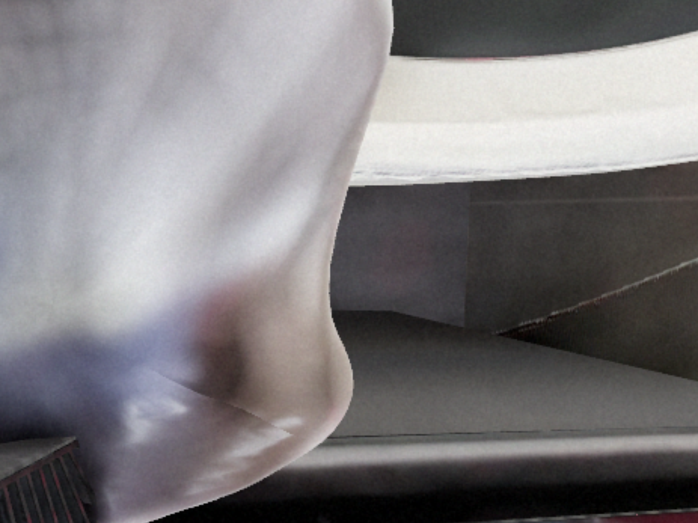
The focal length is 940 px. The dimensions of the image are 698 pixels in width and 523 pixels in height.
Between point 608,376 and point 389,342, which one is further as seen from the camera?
point 389,342

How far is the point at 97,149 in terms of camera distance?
15.2 centimetres

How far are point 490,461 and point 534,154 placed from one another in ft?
0.426

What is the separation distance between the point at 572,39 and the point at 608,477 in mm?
182

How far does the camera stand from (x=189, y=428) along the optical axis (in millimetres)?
158

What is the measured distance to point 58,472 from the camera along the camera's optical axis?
15.3 centimetres

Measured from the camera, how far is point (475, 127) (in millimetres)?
383

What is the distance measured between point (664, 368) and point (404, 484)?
51.7 cm

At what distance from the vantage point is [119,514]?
16.4 centimetres

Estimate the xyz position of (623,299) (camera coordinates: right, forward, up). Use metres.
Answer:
(0.260, 0.879, -0.035)

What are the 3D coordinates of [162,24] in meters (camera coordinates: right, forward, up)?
(-0.031, 0.156, 0.039)

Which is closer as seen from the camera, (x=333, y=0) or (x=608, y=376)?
(x=333, y=0)

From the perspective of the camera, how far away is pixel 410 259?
1.224 meters

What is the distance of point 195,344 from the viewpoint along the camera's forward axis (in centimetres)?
15.9

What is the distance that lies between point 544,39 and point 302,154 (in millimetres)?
241

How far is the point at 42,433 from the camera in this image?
15.6cm

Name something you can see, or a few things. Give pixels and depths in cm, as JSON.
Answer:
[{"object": "cream washing machine", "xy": [554, 124], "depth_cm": 39.2}]
